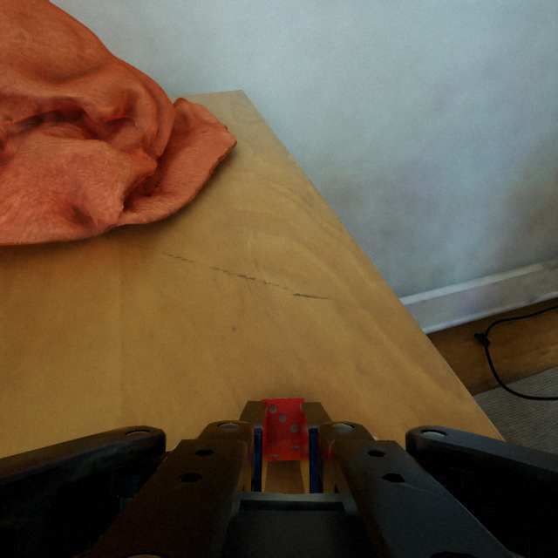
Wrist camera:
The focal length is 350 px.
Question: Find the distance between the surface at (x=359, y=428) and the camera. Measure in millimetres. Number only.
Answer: 81

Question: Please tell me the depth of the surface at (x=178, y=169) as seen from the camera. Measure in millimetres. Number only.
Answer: 265

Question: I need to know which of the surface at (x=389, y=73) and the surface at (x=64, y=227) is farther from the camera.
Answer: surface at (x=389, y=73)

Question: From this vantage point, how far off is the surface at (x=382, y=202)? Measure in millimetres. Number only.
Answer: 712

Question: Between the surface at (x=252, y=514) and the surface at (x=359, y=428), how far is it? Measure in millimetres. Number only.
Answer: 40

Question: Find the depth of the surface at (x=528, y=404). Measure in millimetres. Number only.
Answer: 944

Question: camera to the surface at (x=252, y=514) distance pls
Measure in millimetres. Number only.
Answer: 48

